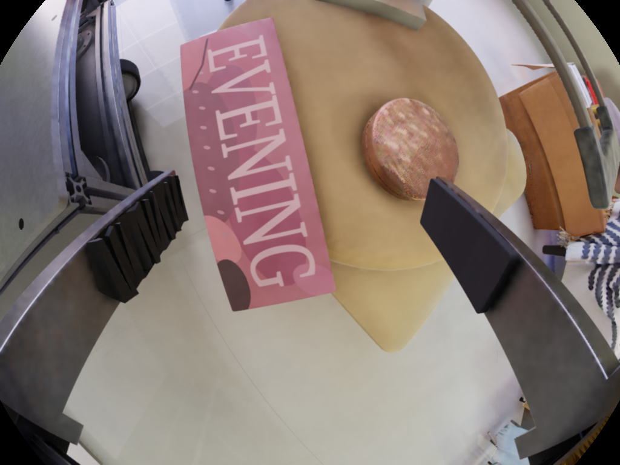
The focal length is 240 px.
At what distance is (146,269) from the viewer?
0.061 metres

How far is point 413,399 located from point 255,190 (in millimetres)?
853

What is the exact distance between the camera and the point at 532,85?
42.9 centimetres

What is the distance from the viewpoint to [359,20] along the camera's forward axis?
15.4 centimetres

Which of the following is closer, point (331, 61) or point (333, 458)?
point (331, 61)

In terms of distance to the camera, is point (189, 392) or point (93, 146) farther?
point (189, 392)

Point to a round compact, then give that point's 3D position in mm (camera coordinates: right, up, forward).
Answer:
(416, 140), at (69, 59, 139)

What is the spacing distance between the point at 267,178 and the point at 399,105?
0.326ft

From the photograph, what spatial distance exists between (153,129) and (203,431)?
0.873 m

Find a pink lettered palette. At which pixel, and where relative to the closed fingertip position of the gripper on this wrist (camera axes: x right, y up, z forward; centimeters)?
(226, 88), offset (-4.7, 7.3, 3.7)

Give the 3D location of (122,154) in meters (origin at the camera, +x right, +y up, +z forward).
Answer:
(-0.230, 0.095, 0.224)

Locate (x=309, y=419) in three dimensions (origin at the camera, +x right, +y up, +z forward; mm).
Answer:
(-3, -551, 570)

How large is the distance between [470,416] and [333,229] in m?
1.214

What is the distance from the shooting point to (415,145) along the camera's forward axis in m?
0.139

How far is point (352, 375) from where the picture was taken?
1.921ft

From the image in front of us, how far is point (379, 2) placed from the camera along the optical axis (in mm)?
139

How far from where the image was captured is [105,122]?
0.216m

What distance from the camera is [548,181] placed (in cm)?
55.6

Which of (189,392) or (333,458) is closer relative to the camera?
(189,392)
